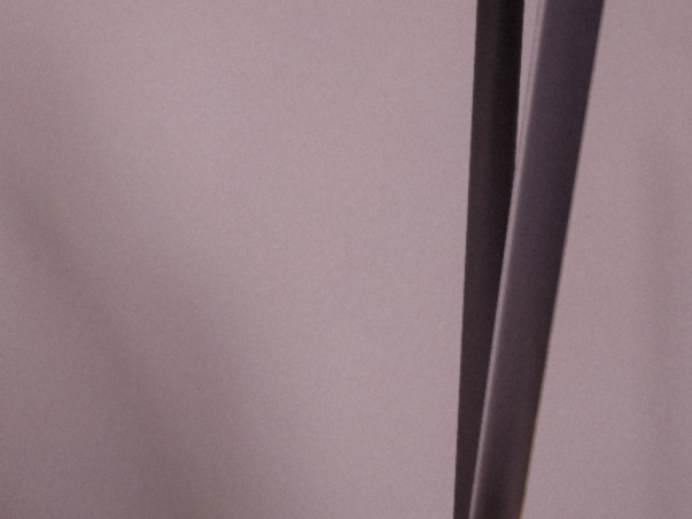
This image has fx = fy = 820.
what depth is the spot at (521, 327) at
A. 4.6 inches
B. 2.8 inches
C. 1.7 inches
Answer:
C.
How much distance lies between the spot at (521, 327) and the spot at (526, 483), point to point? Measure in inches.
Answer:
0.4 inches.
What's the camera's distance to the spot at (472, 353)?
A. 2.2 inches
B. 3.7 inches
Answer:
A.
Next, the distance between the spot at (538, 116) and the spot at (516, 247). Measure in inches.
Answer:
0.3 inches.
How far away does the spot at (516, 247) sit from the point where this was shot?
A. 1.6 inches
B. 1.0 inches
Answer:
A.
